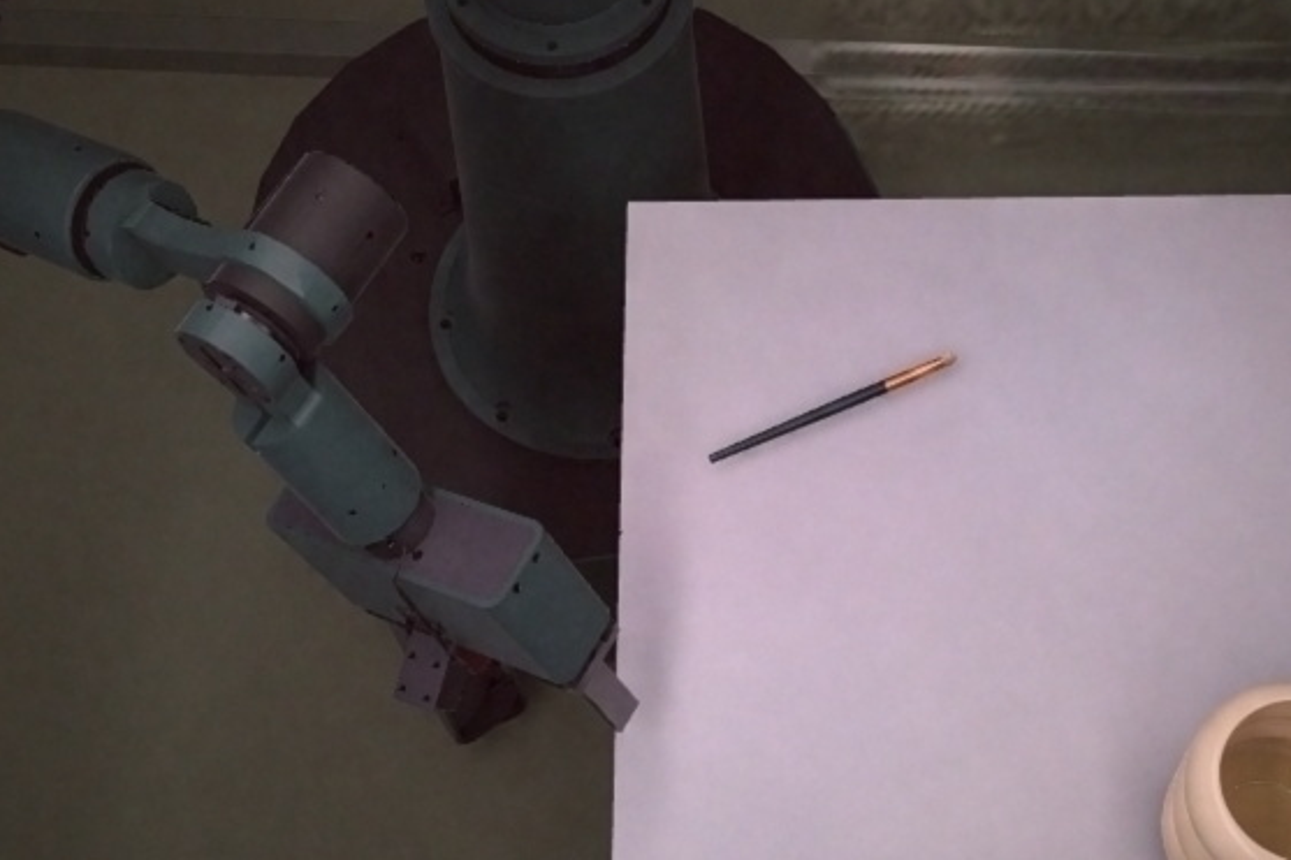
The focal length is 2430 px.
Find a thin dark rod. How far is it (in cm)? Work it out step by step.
Position in the image: (728, 450)
Edge pixels: (709, 460), (957, 355)
Apparent span = √((957 − 709)² + (460 − 355)²) = 269 px
Physical span ≈ 14.7 cm
Depth = focal length × physical span ÷ apparent span = 2430 × 14.7 ÷ 269 = 132.8 cm
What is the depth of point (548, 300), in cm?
160.3
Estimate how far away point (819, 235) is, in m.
1.370
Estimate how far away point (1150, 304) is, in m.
1.342
